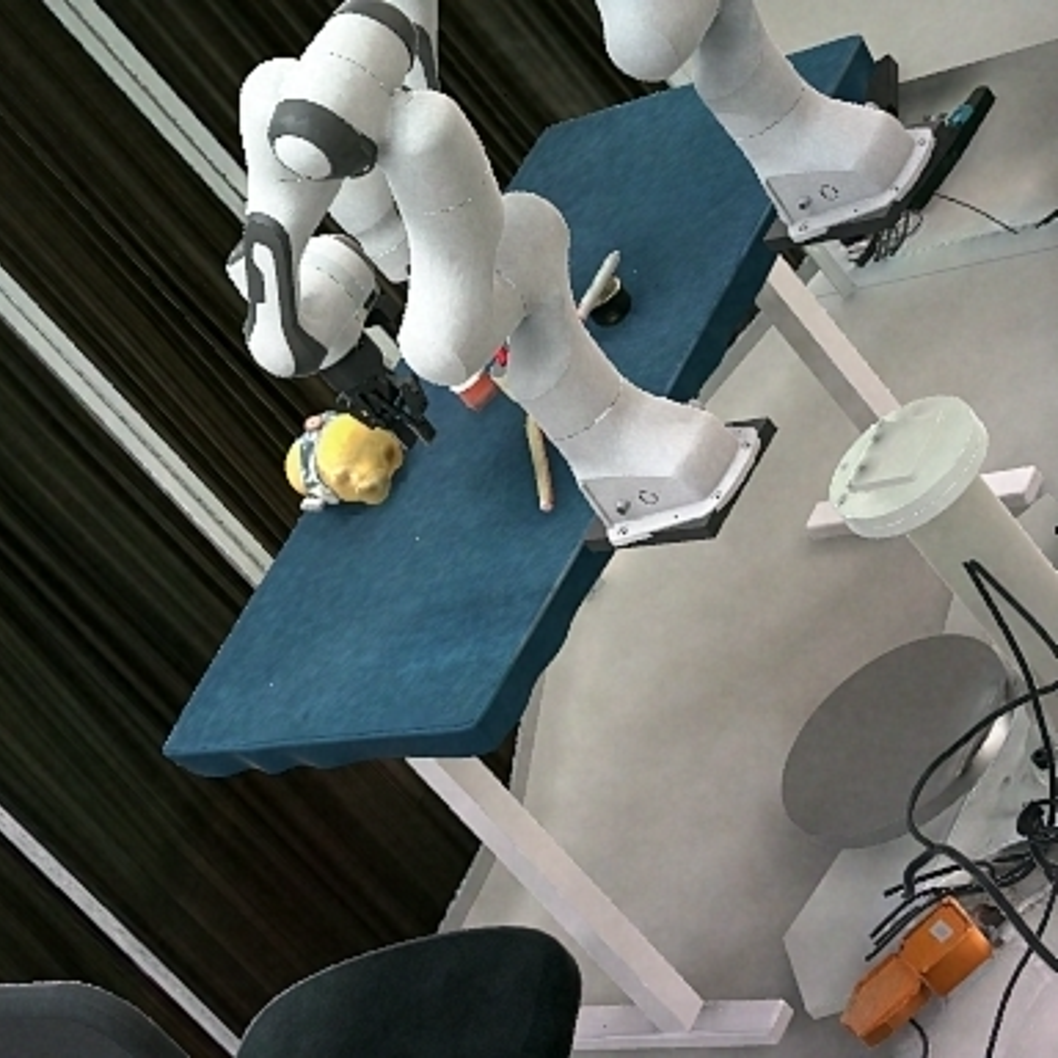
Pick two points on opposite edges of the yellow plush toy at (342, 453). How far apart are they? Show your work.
Physical span ≈ 11.4 cm
Edges: (337, 413), (349, 500)
Apparent span = √((349 − 337)² + (500 − 413)²) = 88 px
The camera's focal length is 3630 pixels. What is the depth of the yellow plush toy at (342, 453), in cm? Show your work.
Distance = focal length × physical span ÷ apparent span = 3630 × 11.4 ÷ 88 = 470.2 cm
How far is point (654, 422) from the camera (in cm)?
415.5
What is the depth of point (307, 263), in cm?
422.2
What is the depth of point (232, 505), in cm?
500.2
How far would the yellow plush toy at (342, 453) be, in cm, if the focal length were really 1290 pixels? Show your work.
Distance = focal length × physical span ÷ apparent span = 1290 × 11.4 ÷ 88 = 167.1 cm
